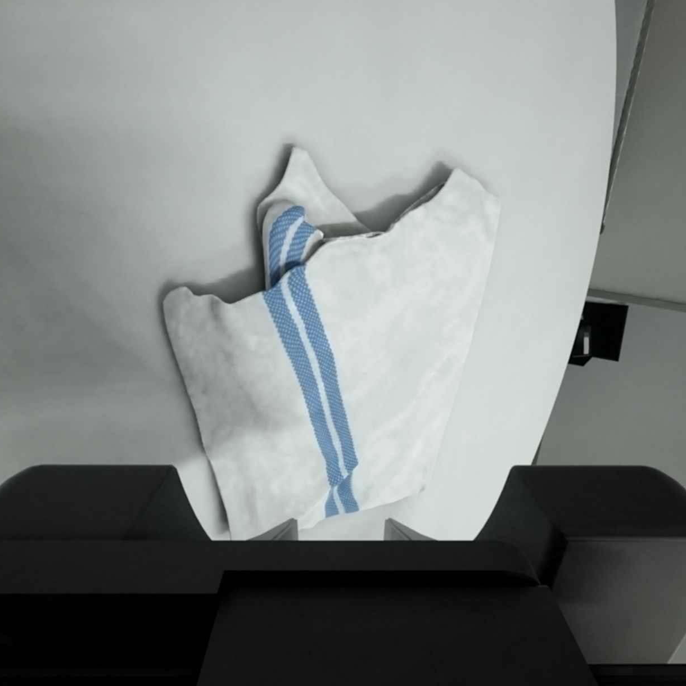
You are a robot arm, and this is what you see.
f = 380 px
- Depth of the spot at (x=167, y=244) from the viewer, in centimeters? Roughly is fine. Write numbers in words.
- fourteen centimetres
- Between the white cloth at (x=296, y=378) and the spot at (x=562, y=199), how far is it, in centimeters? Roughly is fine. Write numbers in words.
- forty-two centimetres
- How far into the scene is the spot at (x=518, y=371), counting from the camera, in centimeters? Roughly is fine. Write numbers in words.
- fifty centimetres
